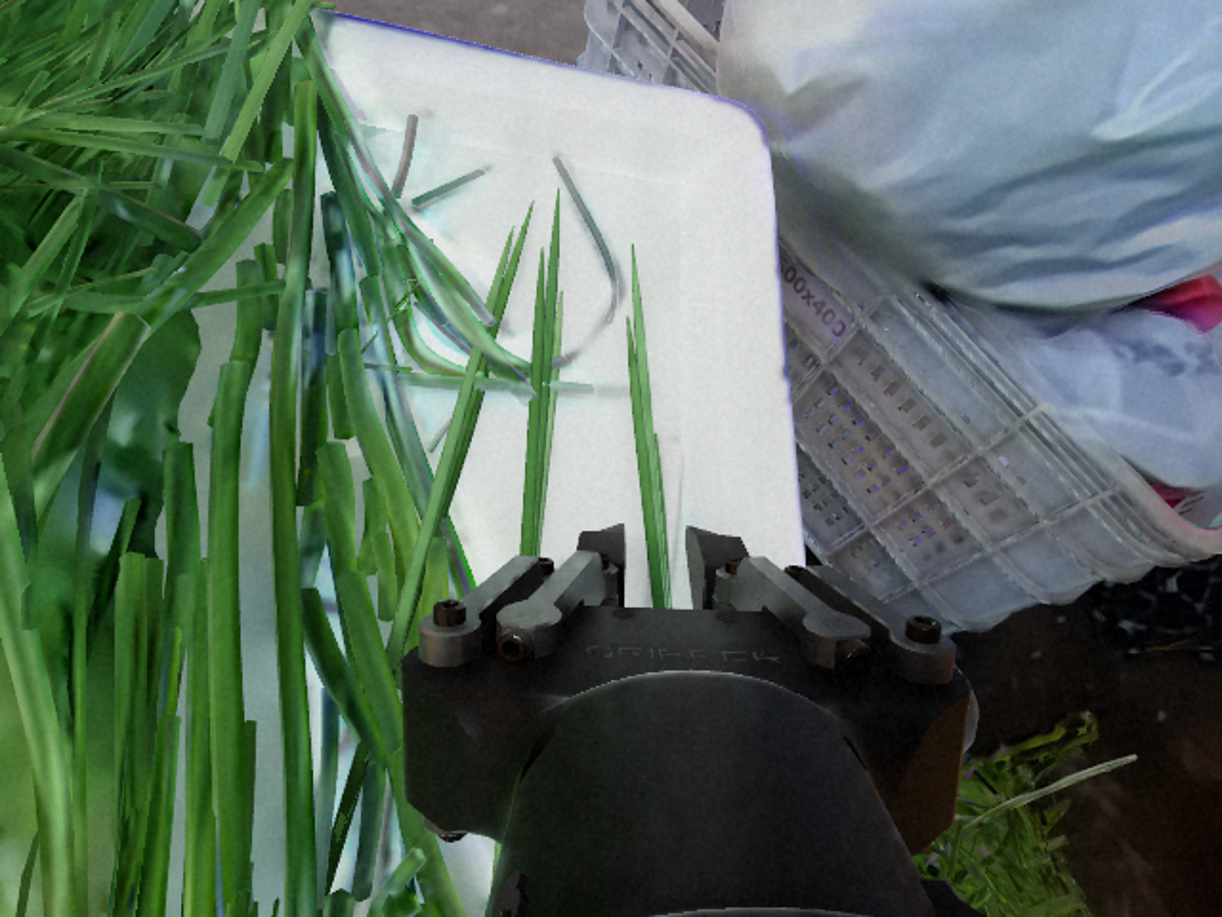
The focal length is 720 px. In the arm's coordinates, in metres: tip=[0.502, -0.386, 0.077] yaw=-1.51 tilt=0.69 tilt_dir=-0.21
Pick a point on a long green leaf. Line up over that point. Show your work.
Long green leaf: at (650, 490)
Where the gripper would land: (650, 538)
Offset right in the picture ~ -0.001 m
Offset up in the picture ~ 0.018 m
Picture right, in the arm's axes = (cos(yaw), sin(yaw)) = (cos(-1.51), sin(-1.51)) = (0.061, -0.998)
Picture up, in the arm's axes = (-sin(yaw), cos(yaw)) = (0.998, 0.061)
Move = offset right * picture right + offset up * picture up = -0.001 * (0.061, -0.998) + 0.018 * (0.998, 0.061) = (0.018, 0.002) m
Goal = tip + move = (0.502, -0.386) + (0.018, 0.002) = (0.520, -0.384) m
Length of the move = sqrt(0.018**2 + 0.002**2) = 0.018 m
Already lined up (within 0.02 m)? 0.018 < 0.02, so yes
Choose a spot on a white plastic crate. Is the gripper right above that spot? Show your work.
White plastic crate: at (1123, 522)
Where the gripper would land: (650, 538)
Offset right in the picture ~ 0.317 m
Offset up in the picture ~ 0.085 m
Picture right, in the arm's axes = (cos(yaw), sin(yaw)) = (cos(-1.51), sin(-1.51)) = (0.061, -0.998)
Picture up, in the arm's axes = (-sin(yaw), cos(yaw)) = (0.998, 0.061)
Move = offset right * picture right + offset up * picture up = 0.317 * (0.061, -0.998) + 0.085 * (0.998, 0.061) = (0.104, -0.311) m
Goal = tip + move = (0.502, -0.386) + (0.104, -0.311) = (0.606, -0.697) m
Length of the move = sqrt(0.104**2 + (-0.311)**2) = 0.328 m
Lined up (within 0.02 m)? 0.328 >= 0.02, so no
